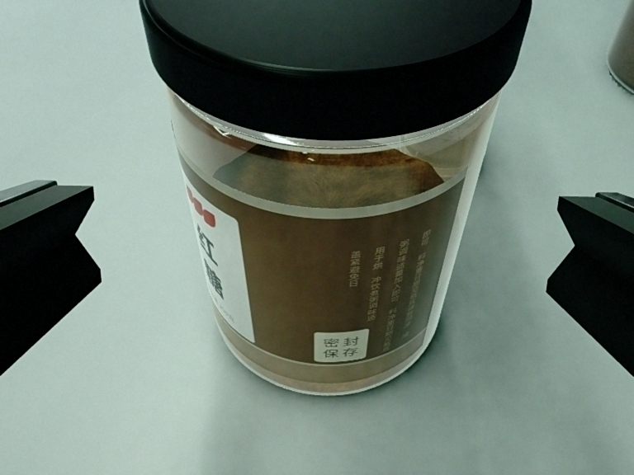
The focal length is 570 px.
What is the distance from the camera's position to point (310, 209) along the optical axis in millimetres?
123

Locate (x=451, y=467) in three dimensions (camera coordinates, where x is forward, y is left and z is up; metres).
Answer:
(0.173, -0.041, -0.070)

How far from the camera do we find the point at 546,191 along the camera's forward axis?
257 mm

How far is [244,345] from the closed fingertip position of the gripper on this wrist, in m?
0.065

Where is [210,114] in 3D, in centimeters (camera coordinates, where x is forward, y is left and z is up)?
(11.2, 2.1, 2.4)

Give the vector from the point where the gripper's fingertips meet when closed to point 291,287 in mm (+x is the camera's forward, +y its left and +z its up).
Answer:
(12, 8, -17)

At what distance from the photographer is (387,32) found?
10.9 centimetres

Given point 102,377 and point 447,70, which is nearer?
point 447,70

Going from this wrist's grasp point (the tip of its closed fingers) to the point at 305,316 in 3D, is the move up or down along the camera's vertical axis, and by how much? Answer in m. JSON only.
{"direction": "down", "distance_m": 0.025}

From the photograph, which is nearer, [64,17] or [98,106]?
[98,106]

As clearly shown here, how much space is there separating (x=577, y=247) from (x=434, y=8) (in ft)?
0.182

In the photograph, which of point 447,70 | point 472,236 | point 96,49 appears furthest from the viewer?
point 96,49

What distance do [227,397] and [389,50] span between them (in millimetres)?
128

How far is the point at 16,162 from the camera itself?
0.884 feet

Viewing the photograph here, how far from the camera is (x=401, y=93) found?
102 millimetres

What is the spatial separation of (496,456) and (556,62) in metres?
0.243

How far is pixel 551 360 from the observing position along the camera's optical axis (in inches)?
7.81

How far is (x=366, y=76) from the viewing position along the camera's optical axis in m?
0.099

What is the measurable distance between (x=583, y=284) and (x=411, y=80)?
0.159 ft

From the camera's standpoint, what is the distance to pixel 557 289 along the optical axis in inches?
4.39

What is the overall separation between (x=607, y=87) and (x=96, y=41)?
295mm

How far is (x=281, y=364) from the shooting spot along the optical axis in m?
0.175

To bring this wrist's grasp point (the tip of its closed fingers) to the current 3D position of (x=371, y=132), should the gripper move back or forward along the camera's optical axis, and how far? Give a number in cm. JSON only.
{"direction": "back", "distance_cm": 2.6}

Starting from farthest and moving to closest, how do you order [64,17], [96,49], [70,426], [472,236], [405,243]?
[64,17]
[96,49]
[472,236]
[70,426]
[405,243]

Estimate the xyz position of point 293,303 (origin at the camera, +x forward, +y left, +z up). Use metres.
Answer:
(0.150, 0.006, -0.017)

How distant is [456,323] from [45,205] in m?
0.153
